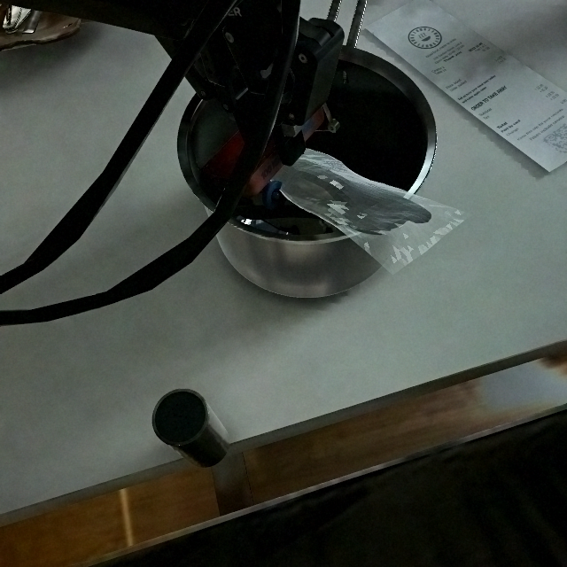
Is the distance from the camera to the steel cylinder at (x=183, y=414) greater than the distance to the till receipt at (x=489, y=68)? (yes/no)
no
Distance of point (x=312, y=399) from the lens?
about 381 mm
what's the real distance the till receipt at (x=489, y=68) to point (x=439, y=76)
about 49 mm
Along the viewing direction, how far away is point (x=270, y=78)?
about 176 mm
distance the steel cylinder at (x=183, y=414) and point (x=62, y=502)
about 147 mm
